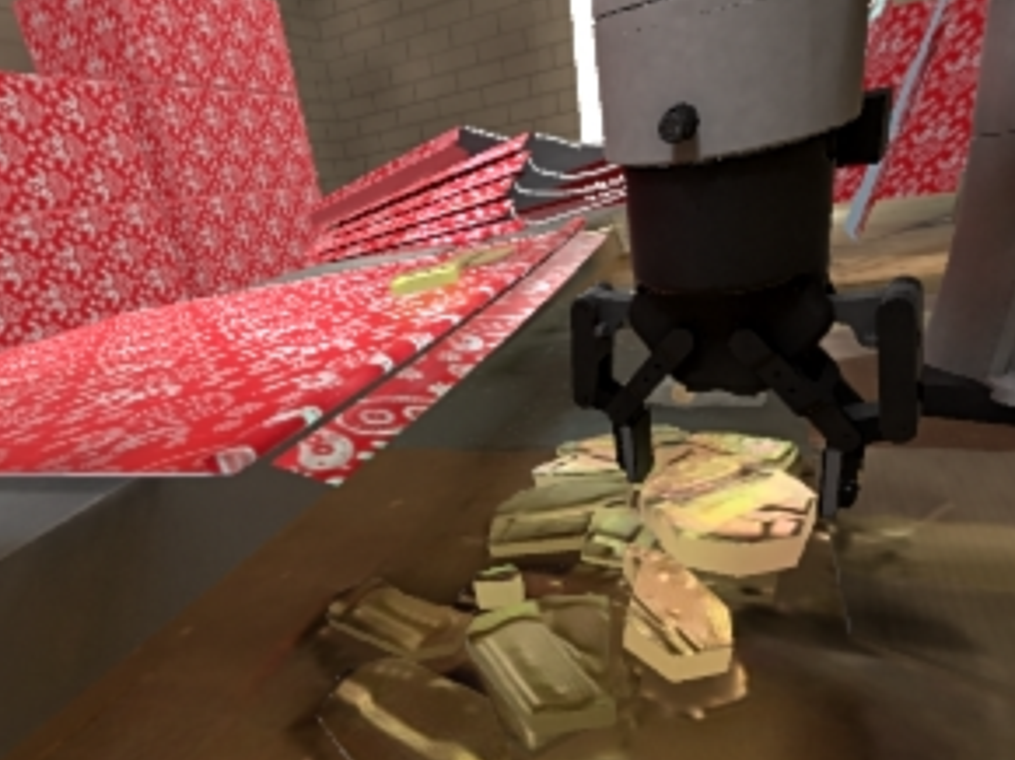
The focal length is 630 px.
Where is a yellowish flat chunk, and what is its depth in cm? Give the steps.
Position in the image: (726, 495)
Endpoints: (648, 522), (815, 508)
Size in pixels = √((815 − 648)² + (522 − 508)²) = 168 px
True size ≈ 7.5 cm
Distance from the camera = focal length × true size ÷ size in pixels = 630 × 7.5 ÷ 168 = 28.1 cm
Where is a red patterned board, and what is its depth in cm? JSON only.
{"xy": [253, 401], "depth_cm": 33.6}
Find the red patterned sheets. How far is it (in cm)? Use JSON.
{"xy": [449, 229], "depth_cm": 125.7}
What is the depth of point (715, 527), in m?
0.284
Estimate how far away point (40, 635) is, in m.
0.245
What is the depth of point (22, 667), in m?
0.240
